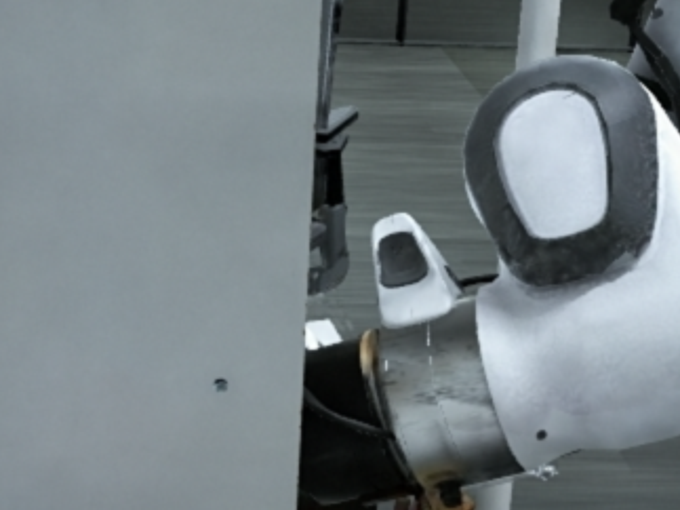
depth of the surface at 108,36
In cm, please. Leave out the unit.
=> 50.0
Do you think the surface at 251,260 or the surface at 474,121 is closer to the camera?
=> surface at 251,260
Estimate how far from the lens the surface at 546,74 is. In cm, please. Leave out the unit.
=> 61.5
Find the depth of the surface at 253,125. In cm, please. Leave out the unit.
=> 51.2
Along the viewing direction, how far away is the surface at 285,407? In cm, please. Leave out the unit.
=> 55.2
I want to know how far the surface at 108,36 is from the surface at 474,121. In cm, please. Leave out the unit.
=> 19.7
